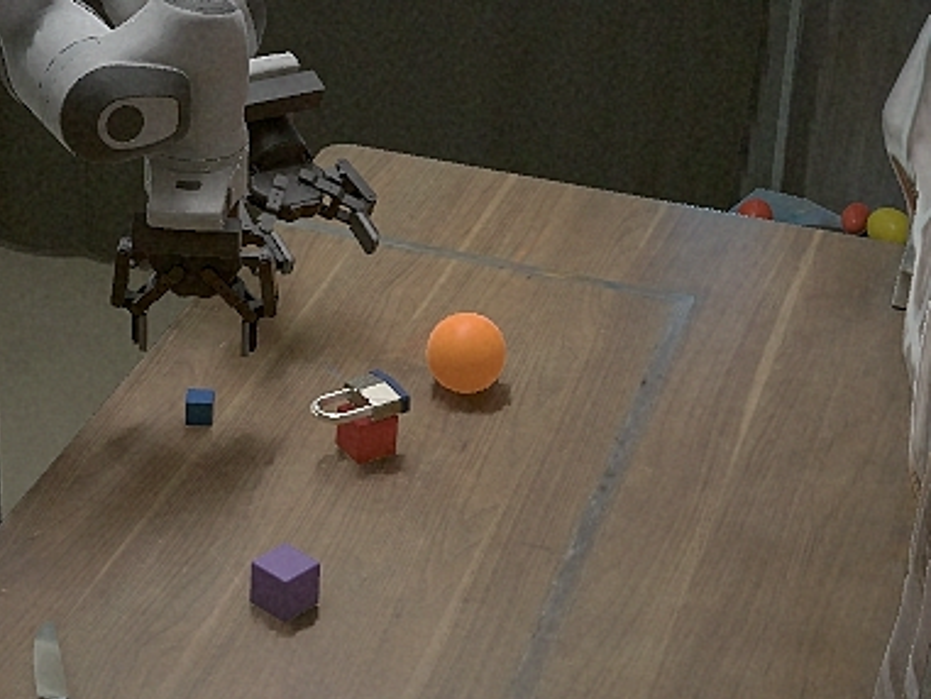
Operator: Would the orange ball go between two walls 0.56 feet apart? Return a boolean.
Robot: true
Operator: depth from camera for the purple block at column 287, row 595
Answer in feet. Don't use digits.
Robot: six feet
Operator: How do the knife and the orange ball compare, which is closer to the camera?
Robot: the knife
